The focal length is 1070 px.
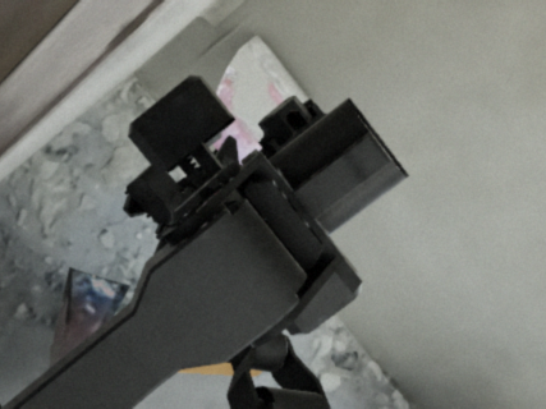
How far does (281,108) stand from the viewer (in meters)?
0.667

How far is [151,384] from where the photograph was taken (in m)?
0.538

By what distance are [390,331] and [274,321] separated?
962mm

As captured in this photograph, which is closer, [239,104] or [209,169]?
[209,169]

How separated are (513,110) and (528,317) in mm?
299

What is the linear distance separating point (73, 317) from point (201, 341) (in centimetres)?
74.8

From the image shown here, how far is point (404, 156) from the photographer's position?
1.272m

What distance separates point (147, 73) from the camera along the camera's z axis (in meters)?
1.437

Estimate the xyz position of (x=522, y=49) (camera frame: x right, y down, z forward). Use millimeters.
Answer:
(255, -159, 1097)

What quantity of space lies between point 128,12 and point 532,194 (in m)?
0.688

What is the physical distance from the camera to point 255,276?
534mm

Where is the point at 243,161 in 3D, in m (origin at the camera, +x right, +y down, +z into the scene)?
(-0.019, -0.028, 0.691)

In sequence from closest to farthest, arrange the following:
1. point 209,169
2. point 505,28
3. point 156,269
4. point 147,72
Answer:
1. point 156,269
2. point 209,169
3. point 505,28
4. point 147,72

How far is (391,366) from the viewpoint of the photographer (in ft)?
4.989

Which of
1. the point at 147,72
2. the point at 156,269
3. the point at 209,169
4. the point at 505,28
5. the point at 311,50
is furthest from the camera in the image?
the point at 147,72

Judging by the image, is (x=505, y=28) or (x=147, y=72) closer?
(x=505, y=28)

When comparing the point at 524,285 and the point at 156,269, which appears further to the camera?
the point at 524,285

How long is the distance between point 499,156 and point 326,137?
640 mm

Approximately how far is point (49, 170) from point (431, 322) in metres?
0.535

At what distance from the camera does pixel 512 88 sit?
113.2 centimetres

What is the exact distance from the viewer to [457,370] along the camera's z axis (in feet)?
4.752

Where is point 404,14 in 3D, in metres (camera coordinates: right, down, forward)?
(0.142, -0.204, 1.151)

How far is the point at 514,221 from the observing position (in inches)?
48.76
